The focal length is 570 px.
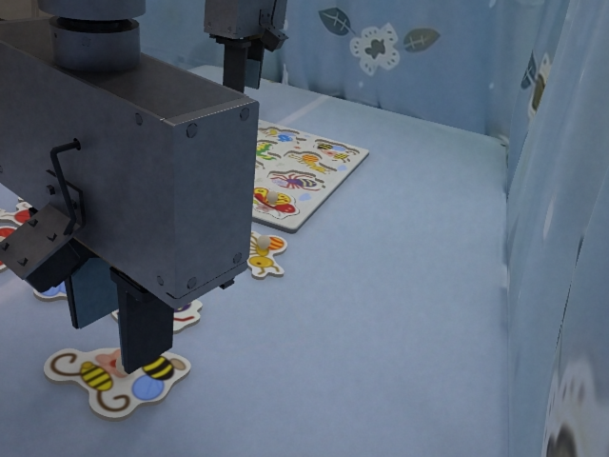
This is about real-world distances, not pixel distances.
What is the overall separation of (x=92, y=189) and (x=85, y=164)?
1.1 cm

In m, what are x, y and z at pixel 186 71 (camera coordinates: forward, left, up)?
(0.244, 0.051, 0.067)

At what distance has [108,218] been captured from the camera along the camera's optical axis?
246 mm

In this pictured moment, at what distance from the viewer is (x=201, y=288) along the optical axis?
0.801 ft

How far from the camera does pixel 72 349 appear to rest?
35.8 cm

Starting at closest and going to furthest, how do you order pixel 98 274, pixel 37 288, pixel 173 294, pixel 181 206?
pixel 181 206, pixel 173 294, pixel 37 288, pixel 98 274

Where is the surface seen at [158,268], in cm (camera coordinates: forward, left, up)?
(23.4, 6.0, -1.7)

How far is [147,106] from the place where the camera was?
20.6 centimetres

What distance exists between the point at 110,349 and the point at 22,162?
0.14 m

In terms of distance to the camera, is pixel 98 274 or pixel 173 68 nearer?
pixel 173 68

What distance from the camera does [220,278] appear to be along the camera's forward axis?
0.827ft

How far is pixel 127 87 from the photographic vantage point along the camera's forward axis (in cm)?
22.1

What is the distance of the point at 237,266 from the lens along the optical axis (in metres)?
0.26

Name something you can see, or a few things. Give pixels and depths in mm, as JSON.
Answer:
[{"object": "white puzzle board", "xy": [281, 168], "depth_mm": 685}]

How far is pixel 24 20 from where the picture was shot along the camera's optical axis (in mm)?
286

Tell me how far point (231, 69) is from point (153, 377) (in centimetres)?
50.1

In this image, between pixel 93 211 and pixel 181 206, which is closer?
pixel 181 206

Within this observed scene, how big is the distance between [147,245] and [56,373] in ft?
0.51
